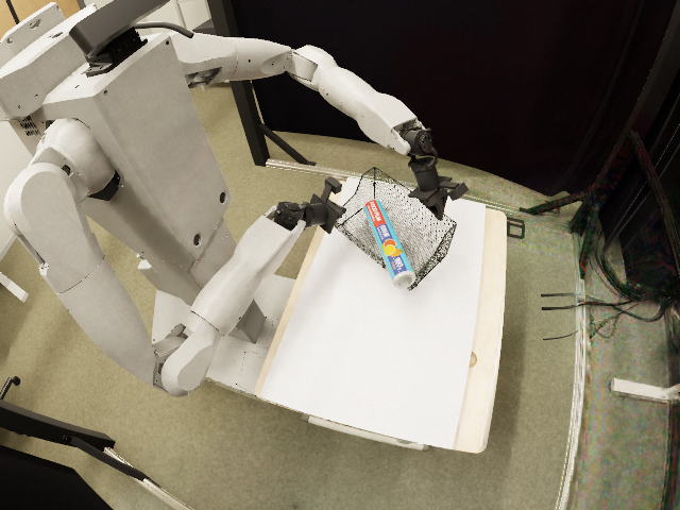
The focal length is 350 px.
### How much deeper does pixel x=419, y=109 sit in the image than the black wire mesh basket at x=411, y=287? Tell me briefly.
Roughly 83.5 centimeters farther from the camera.

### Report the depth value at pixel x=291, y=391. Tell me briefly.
Roughly 83.6 centimeters.

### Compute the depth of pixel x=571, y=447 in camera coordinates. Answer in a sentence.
It's roughly 110.9 centimeters from the lens.

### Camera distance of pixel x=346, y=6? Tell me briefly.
Roughly 135.1 centimeters from the viewpoint.

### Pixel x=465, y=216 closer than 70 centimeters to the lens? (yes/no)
No

